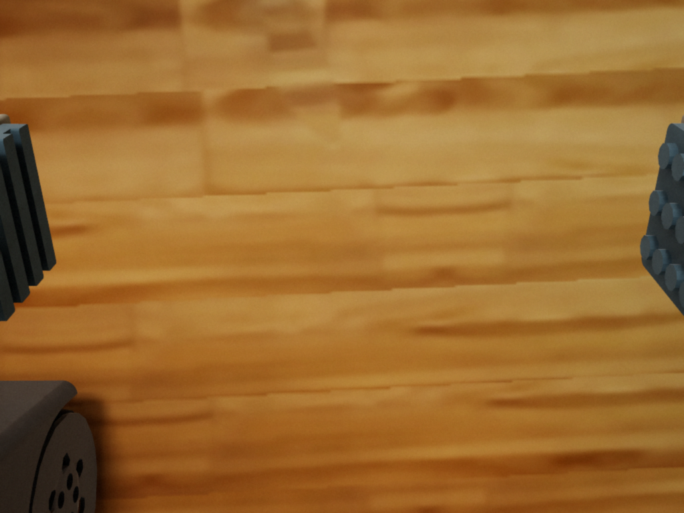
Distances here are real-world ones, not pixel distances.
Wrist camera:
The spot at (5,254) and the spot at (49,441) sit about 0.473 meters from each other.
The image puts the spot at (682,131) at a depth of 0.081 meters.
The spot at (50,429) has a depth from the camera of 0.512 meters.
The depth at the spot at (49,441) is 0.502 meters.
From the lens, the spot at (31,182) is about 0.086 meters away.
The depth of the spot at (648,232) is 0.090 meters.
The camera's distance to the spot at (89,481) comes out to 0.585 meters.
